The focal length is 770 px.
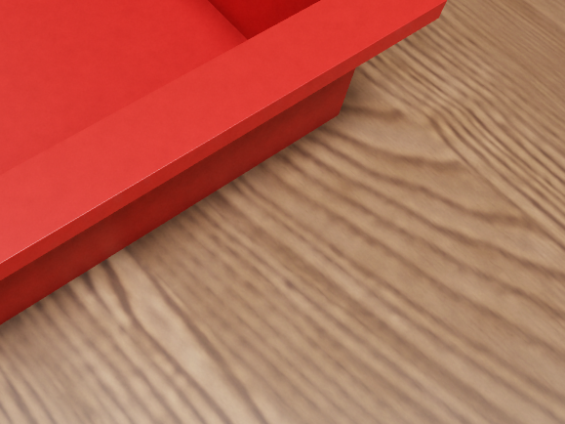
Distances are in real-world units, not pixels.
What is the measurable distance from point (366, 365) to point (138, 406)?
0.242 ft

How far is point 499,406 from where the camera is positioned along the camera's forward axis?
0.25 meters

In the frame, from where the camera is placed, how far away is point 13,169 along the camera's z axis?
191mm

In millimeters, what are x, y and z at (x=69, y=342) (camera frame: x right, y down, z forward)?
(-67, 41, 236)

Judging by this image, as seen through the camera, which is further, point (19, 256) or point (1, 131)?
point (1, 131)

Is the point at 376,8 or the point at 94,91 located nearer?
the point at 376,8

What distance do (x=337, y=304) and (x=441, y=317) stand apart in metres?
0.04

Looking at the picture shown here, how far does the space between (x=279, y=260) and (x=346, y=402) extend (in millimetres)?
52

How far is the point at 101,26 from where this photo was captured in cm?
29.7

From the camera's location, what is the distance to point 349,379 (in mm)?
246

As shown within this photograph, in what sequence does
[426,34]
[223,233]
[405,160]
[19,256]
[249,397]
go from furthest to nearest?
[426,34]
[405,160]
[223,233]
[249,397]
[19,256]

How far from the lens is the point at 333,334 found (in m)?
0.25

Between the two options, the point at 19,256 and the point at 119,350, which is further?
the point at 119,350

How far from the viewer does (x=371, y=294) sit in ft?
0.86

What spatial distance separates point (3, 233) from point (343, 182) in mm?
137

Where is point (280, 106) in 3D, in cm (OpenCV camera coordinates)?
(-0.1, -3.0, 22.0)

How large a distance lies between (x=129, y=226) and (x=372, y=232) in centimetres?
8.6

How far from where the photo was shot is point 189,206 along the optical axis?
26.6 cm

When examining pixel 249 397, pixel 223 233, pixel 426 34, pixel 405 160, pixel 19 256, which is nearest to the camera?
pixel 19 256

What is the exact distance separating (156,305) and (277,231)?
0.05 m

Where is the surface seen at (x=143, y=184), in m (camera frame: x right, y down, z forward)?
(-0.036, -0.007, 0.198)

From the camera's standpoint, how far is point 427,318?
0.26 m

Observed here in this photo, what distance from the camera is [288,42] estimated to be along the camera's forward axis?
0.23 metres
